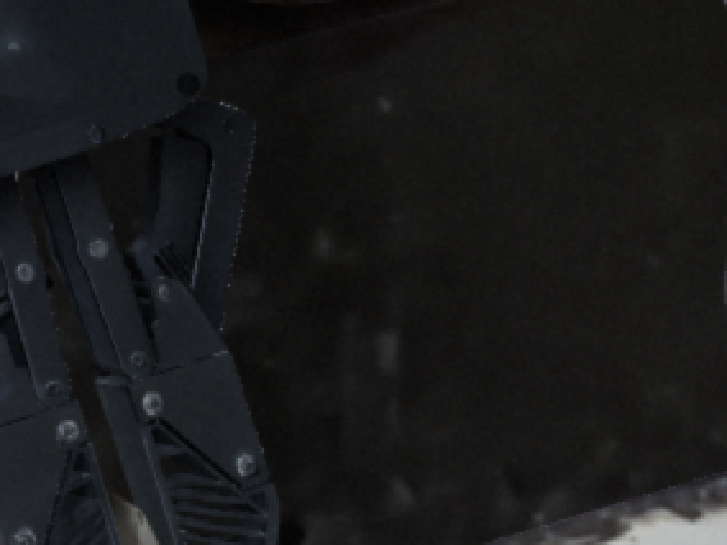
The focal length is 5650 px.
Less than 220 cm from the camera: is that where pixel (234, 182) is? Yes
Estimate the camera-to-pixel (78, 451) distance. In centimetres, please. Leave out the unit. 121
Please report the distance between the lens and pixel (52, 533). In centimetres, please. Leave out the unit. 121
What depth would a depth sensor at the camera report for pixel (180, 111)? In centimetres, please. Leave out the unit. 122
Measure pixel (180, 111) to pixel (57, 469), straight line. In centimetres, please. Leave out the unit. 8
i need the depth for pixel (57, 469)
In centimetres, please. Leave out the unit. 121
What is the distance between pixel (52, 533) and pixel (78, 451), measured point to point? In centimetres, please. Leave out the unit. 2
